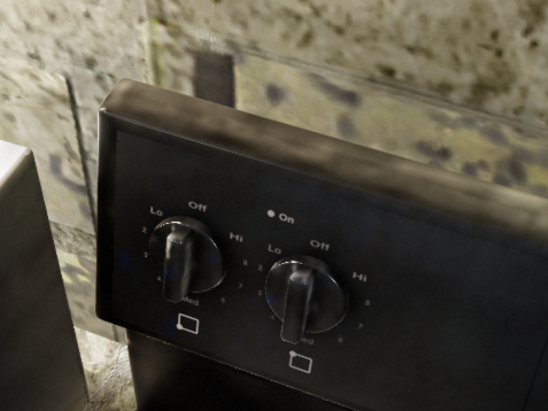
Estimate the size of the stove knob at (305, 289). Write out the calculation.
Real span ~ 4.7 cm
Endpoints: (292, 256), (321, 331)
Span in the image = sqrt((321 - 292)**2 + (331 - 256)**2) = 80 px
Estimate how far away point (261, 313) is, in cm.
60.0
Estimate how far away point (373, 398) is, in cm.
60.0
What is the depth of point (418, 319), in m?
0.560
